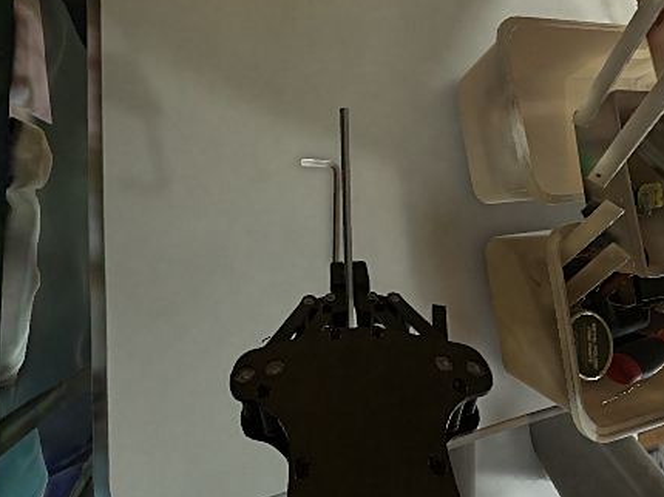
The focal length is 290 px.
depth from camera for the spot at <572, 235>
Report lengths in inches. Return JSON.

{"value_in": 10.1}

Tell me if the spot at <603, 25> is beyond 5 inches from the camera. Return JSON.

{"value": true}

Q: distance between the large hex key at <337, 192> and the spot at <572, 235> (inches)? Return JSON.

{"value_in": 8.4}

Out of the dark hex key at <346, 243> and the large hex key at <337, 192>, which one is the farther away? Return JSON.

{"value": "large hex key"}

Camera distance of the spot at <487, 494> (inches)? Return JSON.

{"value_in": 25.4}

Which has the larger distance to the camera, the spot at <488, 264> or the spot at <595, 425>? Return JSON.

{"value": "spot at <488, 264>"}

